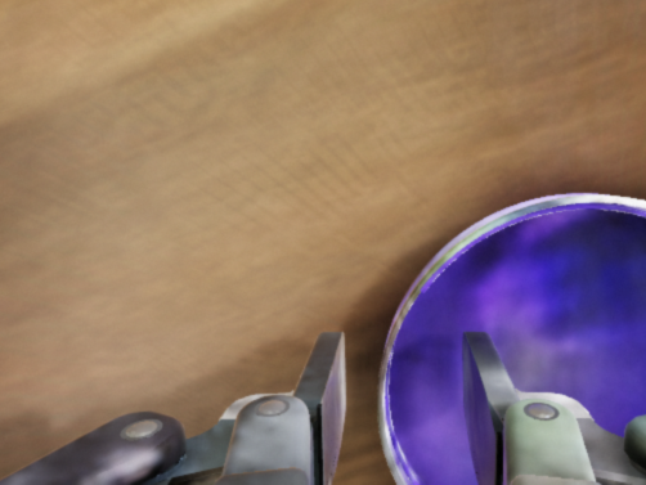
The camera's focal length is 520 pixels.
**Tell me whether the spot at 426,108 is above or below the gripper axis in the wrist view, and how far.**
up: 0.065 meters

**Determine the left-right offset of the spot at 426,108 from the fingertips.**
right: 0.005 meters

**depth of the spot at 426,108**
~0.130 meters

